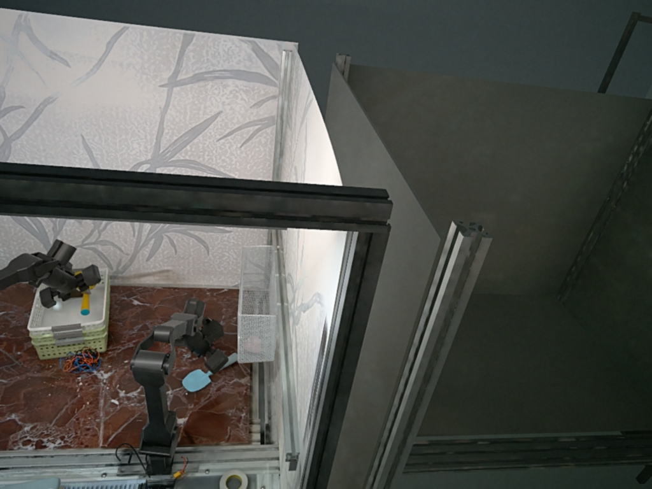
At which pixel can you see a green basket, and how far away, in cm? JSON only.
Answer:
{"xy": [102, 330], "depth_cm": 146.3}

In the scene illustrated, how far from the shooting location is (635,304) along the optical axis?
178.6 centimetres

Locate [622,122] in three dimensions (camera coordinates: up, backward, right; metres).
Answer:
(0.454, -1.734, 1.104)

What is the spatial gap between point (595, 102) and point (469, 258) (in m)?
1.434

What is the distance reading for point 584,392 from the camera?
1661mm

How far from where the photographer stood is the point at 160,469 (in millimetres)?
1200

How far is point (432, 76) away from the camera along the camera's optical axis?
5.095 ft

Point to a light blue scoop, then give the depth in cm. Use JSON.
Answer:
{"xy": [191, 383], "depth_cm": 146.0}

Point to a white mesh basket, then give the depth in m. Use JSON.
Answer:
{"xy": [272, 288], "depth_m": 1.488}

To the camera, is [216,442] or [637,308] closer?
[216,442]

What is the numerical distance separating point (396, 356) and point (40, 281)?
1.082 meters

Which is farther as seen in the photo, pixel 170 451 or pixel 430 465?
pixel 430 465

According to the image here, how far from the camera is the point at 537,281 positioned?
212.6 centimetres

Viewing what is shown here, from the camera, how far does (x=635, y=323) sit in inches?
70.17

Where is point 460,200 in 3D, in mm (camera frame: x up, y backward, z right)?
(174, -1834, 528)

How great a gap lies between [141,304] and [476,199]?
1.350m

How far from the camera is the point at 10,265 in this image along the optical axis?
1247mm

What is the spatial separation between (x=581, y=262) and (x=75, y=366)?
2002 mm

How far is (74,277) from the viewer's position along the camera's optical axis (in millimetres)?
1440

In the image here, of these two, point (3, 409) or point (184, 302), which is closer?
point (3, 409)
